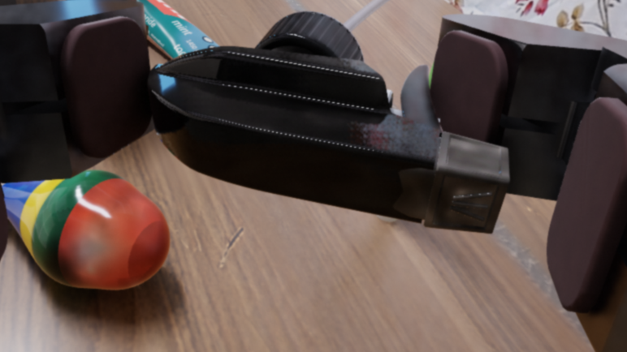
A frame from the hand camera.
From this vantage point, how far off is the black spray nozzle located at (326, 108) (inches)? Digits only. 4.7
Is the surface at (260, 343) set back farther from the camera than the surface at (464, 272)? No
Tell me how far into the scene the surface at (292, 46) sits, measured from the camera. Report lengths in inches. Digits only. 5.5
